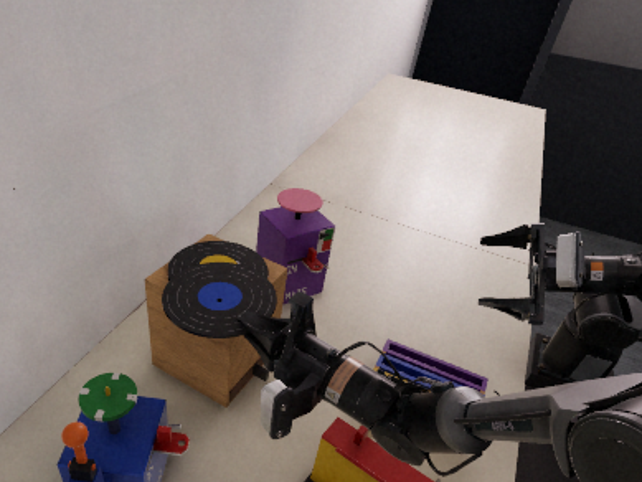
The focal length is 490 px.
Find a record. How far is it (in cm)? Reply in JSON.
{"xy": [192, 297], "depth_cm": 64.2}
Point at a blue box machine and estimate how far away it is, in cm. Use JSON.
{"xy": [111, 423], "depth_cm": 58.2}
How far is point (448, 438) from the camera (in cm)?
41.7
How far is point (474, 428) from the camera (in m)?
0.40
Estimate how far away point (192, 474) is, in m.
0.69
